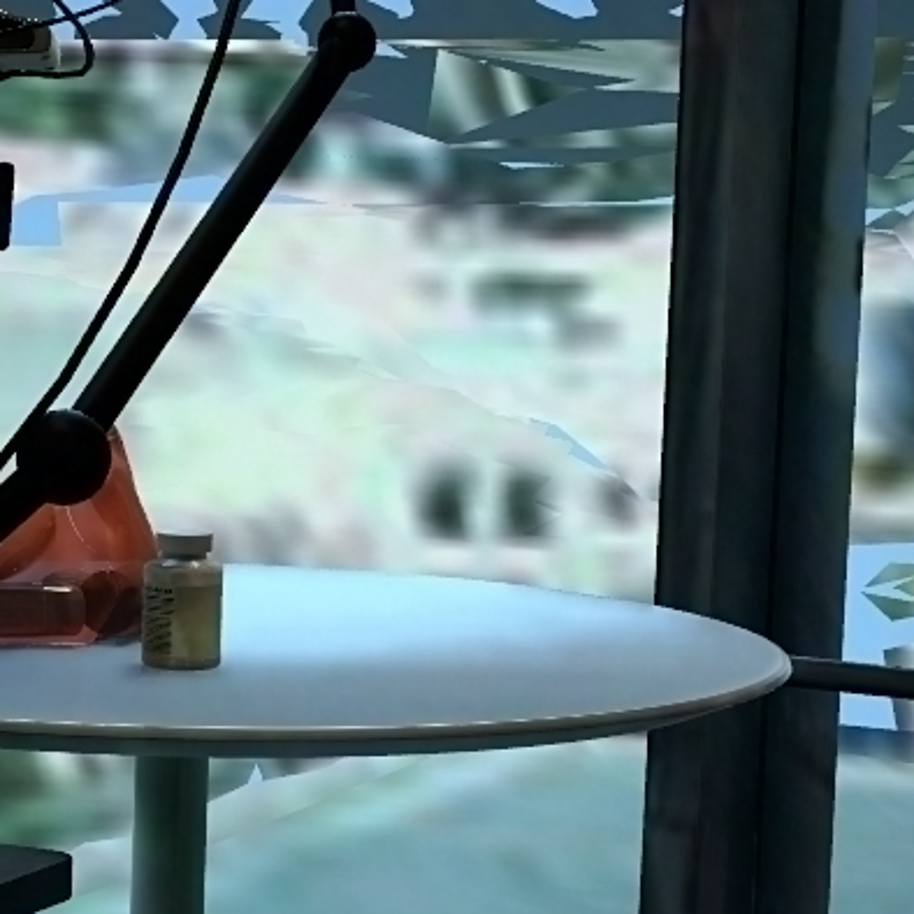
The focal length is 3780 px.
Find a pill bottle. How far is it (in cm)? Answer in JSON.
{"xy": [177, 599], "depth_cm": 260.6}
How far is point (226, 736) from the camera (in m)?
2.372
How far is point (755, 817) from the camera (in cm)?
389.4
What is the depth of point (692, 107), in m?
3.667
